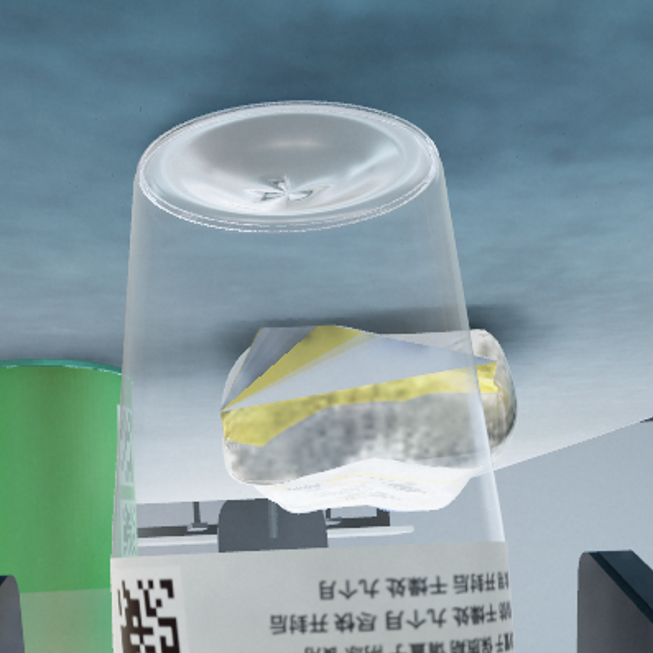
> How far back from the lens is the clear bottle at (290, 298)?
5.3 in
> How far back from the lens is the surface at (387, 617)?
4.8 in
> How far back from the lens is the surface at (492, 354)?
12.0 in
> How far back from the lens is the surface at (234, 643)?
4.9 in
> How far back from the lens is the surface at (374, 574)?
4.9 in
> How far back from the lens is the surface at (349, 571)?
4.9 in
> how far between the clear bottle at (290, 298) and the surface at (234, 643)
1.9 in
